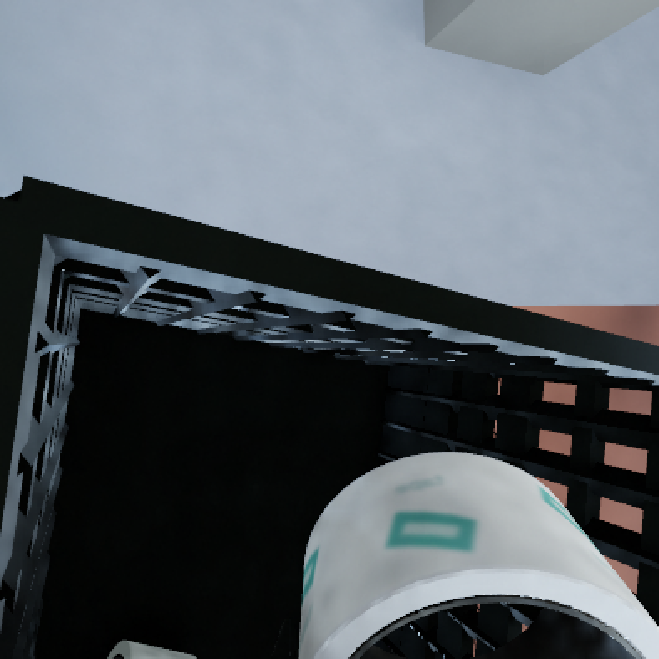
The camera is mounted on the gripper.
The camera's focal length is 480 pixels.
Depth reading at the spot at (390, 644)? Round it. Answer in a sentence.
Looking through the camera, the spot at (390, 644) is about 0.40 m away.
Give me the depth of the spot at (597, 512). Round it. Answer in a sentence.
From the viewpoint of this photo, the spot at (597, 512) is 0.28 m away.
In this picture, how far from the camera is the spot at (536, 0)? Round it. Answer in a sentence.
Measured from the camera, the spot at (536, 0) is 1.34 m away.
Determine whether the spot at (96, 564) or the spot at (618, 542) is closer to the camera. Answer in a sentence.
Comparing the spot at (96, 564) and the spot at (618, 542), the smaller distance from the camera belongs to the spot at (618, 542).
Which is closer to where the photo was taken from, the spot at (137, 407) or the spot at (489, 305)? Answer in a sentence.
Checking the spot at (137, 407) against the spot at (489, 305), the one with less depth is the spot at (489, 305).
